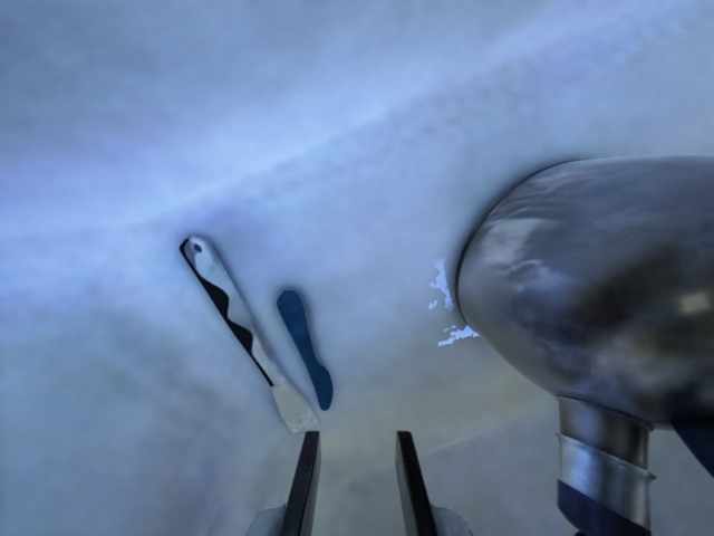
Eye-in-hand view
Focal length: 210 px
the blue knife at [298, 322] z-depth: 194 millimeters
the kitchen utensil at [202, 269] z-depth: 165 millimeters
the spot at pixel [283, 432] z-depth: 256 millimeters
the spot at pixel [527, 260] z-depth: 136 millimeters
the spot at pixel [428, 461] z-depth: 293 millimeters
